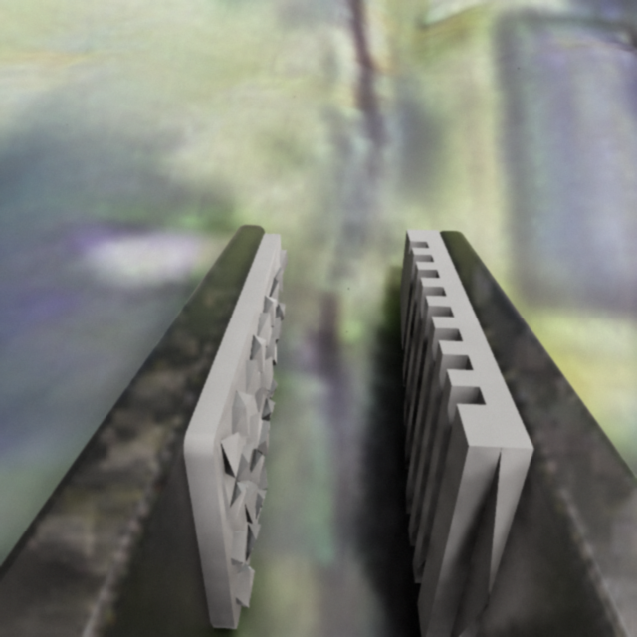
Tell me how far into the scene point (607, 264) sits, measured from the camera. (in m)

0.067m

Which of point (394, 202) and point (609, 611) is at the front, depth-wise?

point (609, 611)

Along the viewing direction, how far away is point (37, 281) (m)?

0.060m

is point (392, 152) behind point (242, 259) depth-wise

yes

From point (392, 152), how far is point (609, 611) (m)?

0.065m

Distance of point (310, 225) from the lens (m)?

0.069m

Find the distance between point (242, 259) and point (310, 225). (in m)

0.016m

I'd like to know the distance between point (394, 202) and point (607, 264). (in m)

0.030m

